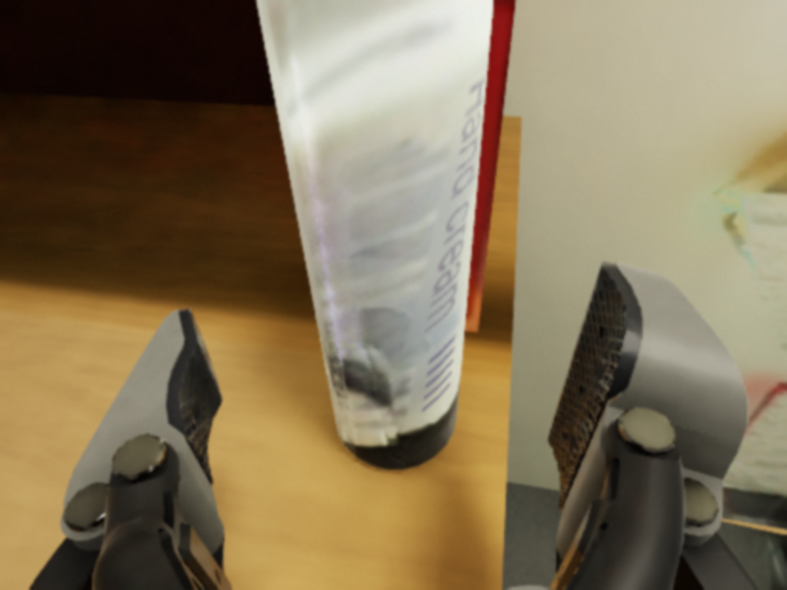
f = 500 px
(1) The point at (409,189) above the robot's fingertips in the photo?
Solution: Yes
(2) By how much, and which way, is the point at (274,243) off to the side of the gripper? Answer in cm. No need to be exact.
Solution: Left 8 cm
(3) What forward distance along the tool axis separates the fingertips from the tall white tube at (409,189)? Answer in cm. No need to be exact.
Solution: 1 cm
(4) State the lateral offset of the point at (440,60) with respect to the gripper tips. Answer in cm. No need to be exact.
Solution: Right 1 cm
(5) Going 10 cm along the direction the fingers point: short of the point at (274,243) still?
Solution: Yes
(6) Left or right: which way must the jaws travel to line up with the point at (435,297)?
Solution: Right
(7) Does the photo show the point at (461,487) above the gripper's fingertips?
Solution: No
